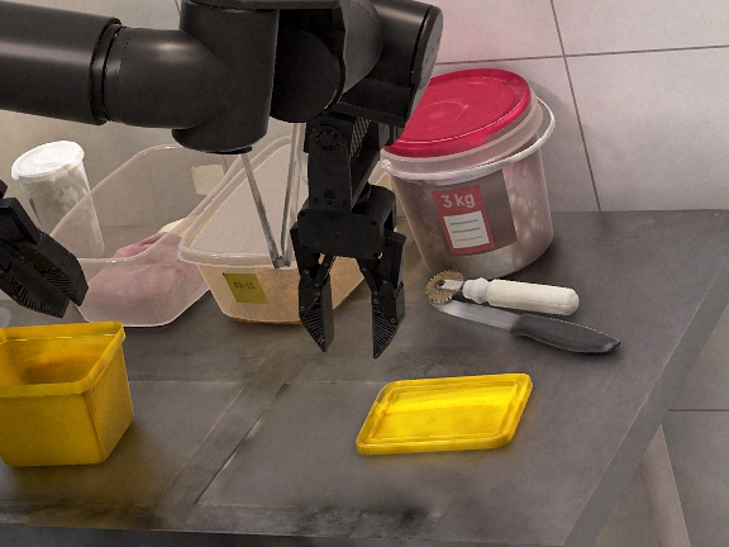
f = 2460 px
The Euclidean distance from the clear bucket at column 461, row 205 to the black handled knife at column 544, row 332 measures 0.6 feet.
The Euclidean distance from the point at column 716, row 220 to the point at column 684, row 264 measures 0.3 feet.
The Euclidean distance from the point at column 367, row 313 to the point at column 409, row 486 measures 1.1 feet.
The Euclidean distance from the point at column 489, row 191 to the point at column 167, row 542 measures 1.6 feet.
The z-distance from the camera to the clear bucket at column 461, row 205 is 8.3 feet.
The point at column 684, row 264 appears at a camera distance of 8.2 feet.
